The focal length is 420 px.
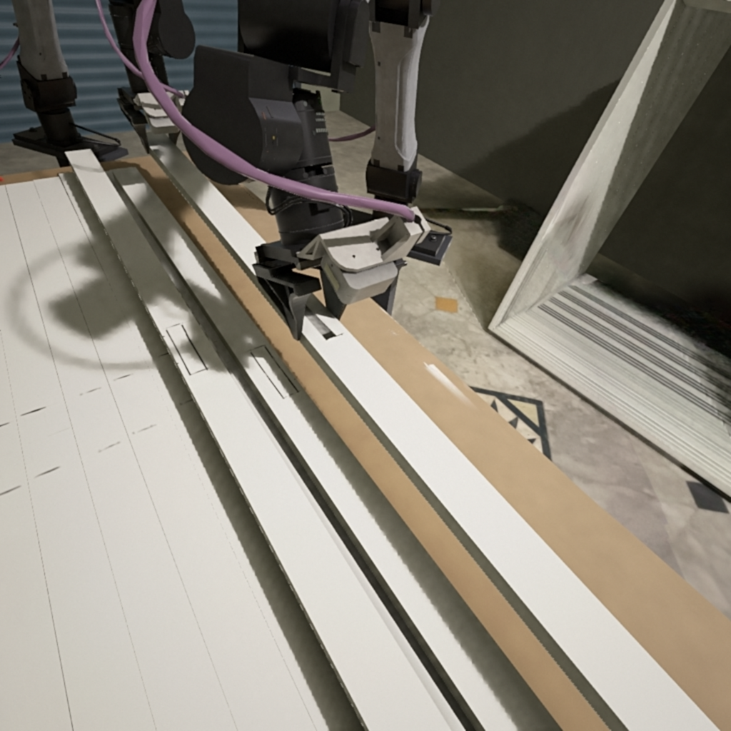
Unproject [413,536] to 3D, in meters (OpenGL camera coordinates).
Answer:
(0.040, -0.143, -0.351)

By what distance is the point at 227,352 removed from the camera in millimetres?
506

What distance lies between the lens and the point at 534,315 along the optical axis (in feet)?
6.610

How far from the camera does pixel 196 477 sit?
0.390 meters

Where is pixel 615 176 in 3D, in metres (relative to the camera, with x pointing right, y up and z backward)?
(1.071, 0.808, -1.794)

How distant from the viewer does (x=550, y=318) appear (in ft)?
6.598

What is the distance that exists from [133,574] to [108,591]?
1.9cm

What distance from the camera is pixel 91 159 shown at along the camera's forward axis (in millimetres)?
760

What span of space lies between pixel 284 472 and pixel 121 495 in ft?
0.487

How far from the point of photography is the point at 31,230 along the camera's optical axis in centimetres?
65.0

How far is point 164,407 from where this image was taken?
441 millimetres

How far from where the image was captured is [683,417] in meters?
1.640

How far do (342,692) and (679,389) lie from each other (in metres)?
1.981

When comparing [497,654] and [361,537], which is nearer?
[497,654]

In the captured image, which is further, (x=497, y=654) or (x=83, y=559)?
(x=83, y=559)

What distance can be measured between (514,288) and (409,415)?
5.319ft

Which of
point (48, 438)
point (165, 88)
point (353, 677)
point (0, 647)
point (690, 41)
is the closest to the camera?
point (353, 677)
